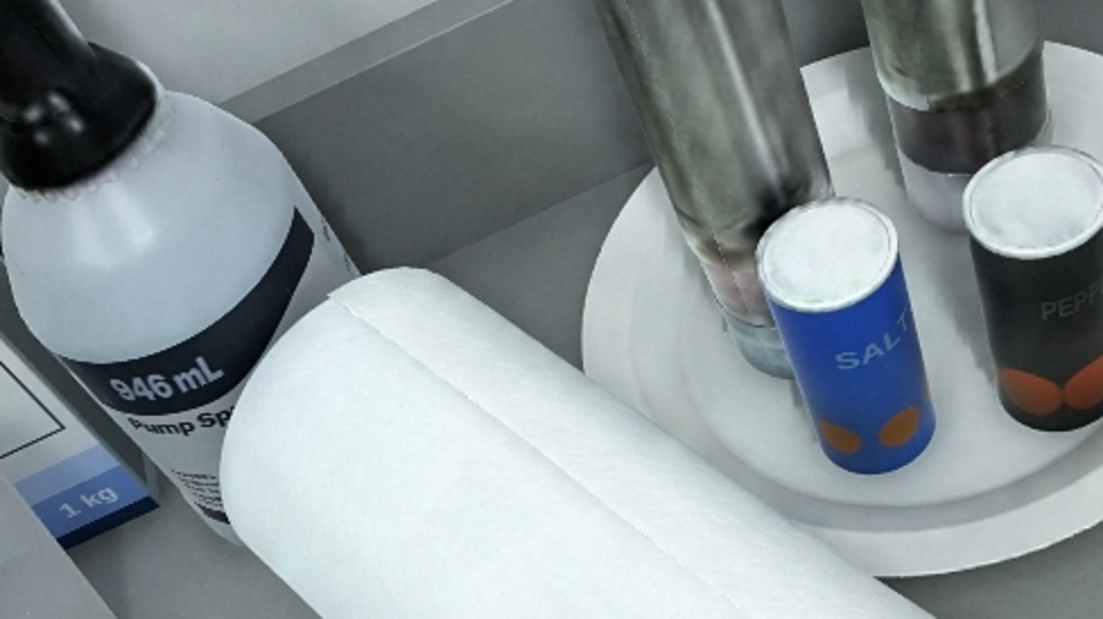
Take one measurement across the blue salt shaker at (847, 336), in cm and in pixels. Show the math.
Actual size ≈ 3.9 cm
Opposite edges: (786, 352), (914, 320)
Apparent size = √((914 - 786)² + (352 - 320)²) = 132 px
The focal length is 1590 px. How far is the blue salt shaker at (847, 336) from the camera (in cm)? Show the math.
Depth = focal length · actual size / apparent size = 1590 · 3.9 / 132 = 47.0 cm
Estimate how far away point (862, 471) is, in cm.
50.9
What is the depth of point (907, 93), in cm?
50.7
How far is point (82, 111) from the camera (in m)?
0.449
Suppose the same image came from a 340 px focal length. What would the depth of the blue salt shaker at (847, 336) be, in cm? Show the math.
Depth = focal length · actual size / apparent size = 340 · 3.9 / 132 = 10.0 cm
